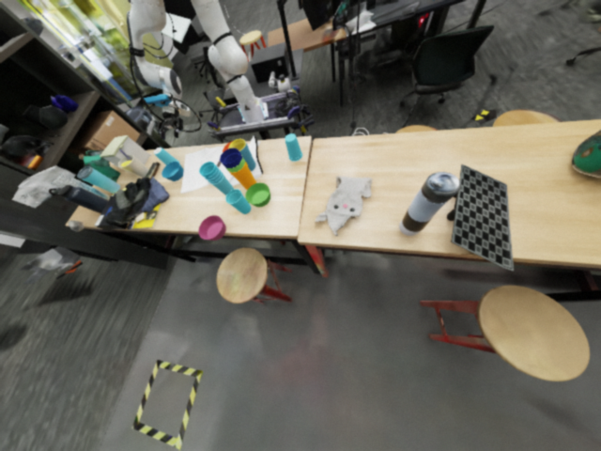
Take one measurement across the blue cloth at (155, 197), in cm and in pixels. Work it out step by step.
Actual size ≈ 16.4 cm
Edges: (145, 212), (164, 187)
Size in pixels = √((164 − 145)² + (212 − 187)²) = 31 px
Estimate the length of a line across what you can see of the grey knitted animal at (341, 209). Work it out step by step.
Actual size ≈ 26.5 cm
Edges: (331, 231), (357, 177)
Size in pixels = √((357 − 331)² + (231 − 177)²) = 60 px
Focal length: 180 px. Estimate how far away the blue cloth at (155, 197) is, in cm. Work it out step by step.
Distance = focal length × actual size / size in pixels = 180 × 16.4 / 31 = 95.2 cm
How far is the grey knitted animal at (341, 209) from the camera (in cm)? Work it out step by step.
Distance = focal length × actual size / size in pixels = 180 × 26.5 / 60 = 79.5 cm
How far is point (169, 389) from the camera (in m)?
1.529
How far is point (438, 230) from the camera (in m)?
0.651
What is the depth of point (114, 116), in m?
1.617
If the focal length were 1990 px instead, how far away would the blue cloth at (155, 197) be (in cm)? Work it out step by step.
Distance = focal length × actual size / size in pixels = 1990 × 16.4 / 31 = 1052.8 cm
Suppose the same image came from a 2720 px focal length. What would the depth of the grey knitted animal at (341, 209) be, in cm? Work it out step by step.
Distance = focal length × actual size / size in pixels = 2720 × 26.5 / 60 = 1201.3 cm
